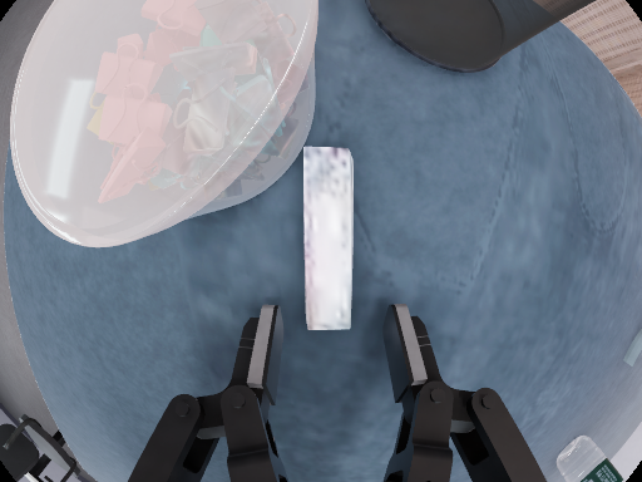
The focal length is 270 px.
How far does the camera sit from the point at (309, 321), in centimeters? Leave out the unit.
11.8
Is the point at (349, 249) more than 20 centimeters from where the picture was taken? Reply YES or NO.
NO
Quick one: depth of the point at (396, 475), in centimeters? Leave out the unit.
6.4
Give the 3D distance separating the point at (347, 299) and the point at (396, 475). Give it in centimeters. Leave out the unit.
7.6
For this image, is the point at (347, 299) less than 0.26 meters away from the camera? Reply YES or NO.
YES
